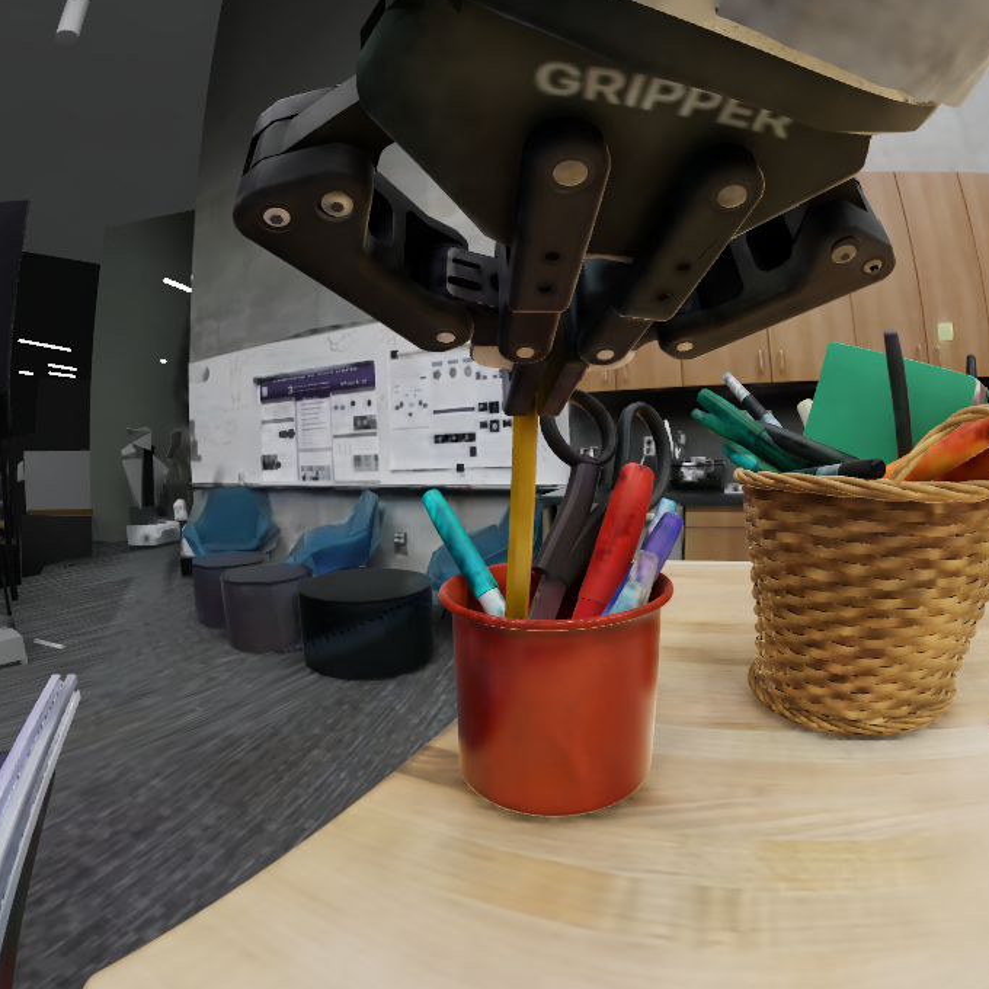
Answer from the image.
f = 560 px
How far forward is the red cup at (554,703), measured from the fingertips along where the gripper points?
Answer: The red cup at (554,703) is 0.032 metres ahead.
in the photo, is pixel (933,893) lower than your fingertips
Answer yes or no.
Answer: Yes.
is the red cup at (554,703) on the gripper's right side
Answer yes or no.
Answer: yes
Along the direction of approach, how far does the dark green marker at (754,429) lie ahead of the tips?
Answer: 0.085 metres or so.
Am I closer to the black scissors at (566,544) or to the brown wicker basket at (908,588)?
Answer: That's the black scissors.
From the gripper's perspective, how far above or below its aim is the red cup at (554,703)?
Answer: Approximately 0.095 metres down.
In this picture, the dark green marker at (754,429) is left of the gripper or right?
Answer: right
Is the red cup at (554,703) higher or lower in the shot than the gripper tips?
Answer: The red cup at (554,703) is lower in the shot.
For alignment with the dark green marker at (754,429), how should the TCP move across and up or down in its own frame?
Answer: The gripper should go 0.141 metres right and 0.024 metres up.
